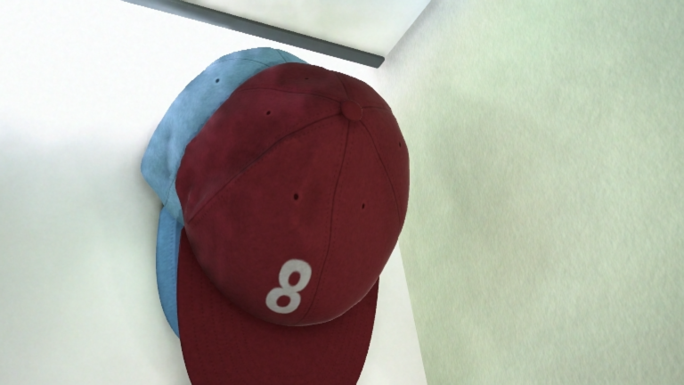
Looking through the camera, point column 61, row 260 is about 35.1 cm away.
The camera's distance to point column 586, row 134 comes out to 33.2 cm.
The camera sees point column 643, row 296 at a depth of 28.9 cm.
Looking through the camera, point column 571, row 115 is about 34.3 cm away.
In the real scene, point column 643, row 296 and point column 599, row 330 are separated by 3.5 cm, point to point.
